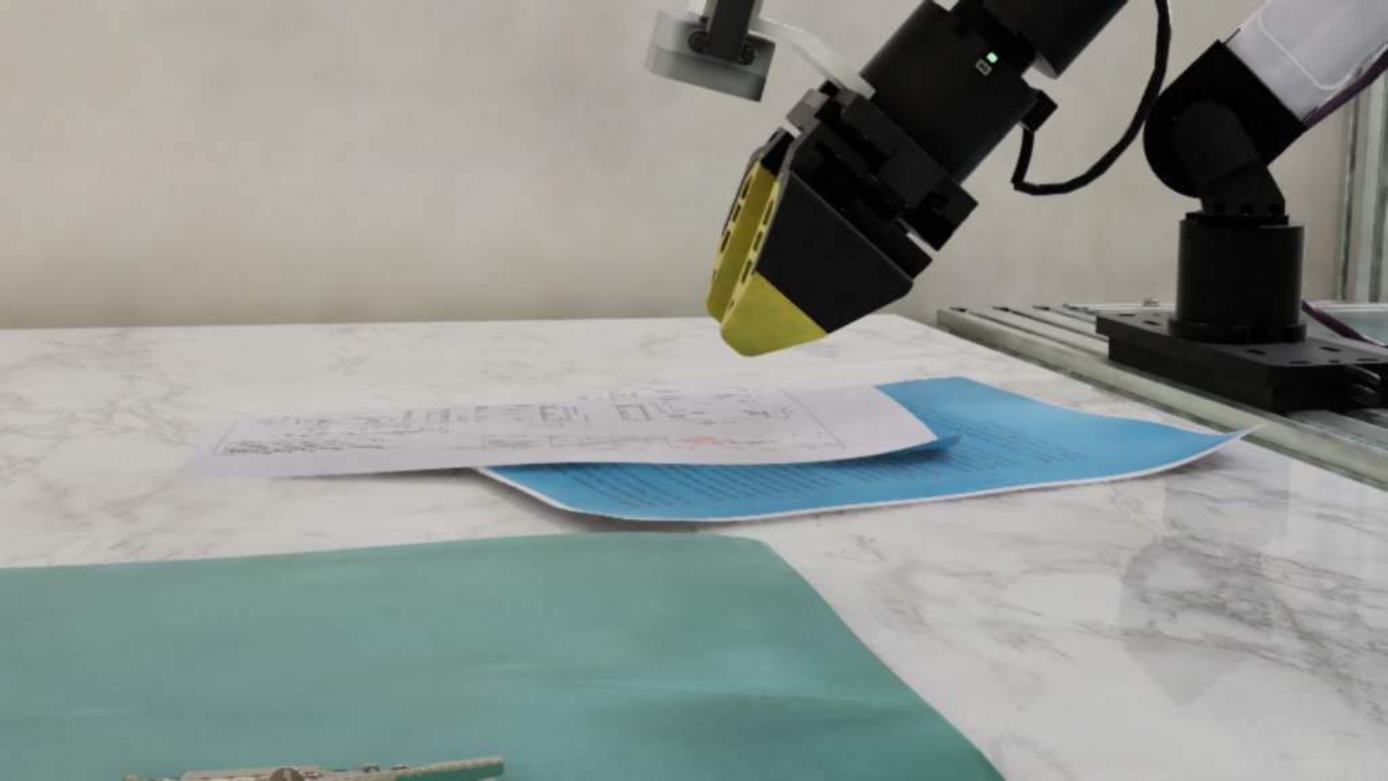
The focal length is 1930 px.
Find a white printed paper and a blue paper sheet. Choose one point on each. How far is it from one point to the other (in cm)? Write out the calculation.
White printed paper: at (538, 437), depth ~ 78.6 cm
Blue paper sheet: at (1003, 425), depth ~ 81.9 cm
Offset in the image plane ~ 19.5 cm
Depth offset = 81.9 - 78.6 = 3.3 cm
Total distance = sqrt(offset in the image plane**2 + depth offset**2) = sqrt(19.5**2 + 3.3**2) = 19.8 cm
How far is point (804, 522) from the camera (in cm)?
65.7
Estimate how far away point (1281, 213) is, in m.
0.937
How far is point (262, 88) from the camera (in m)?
1.170
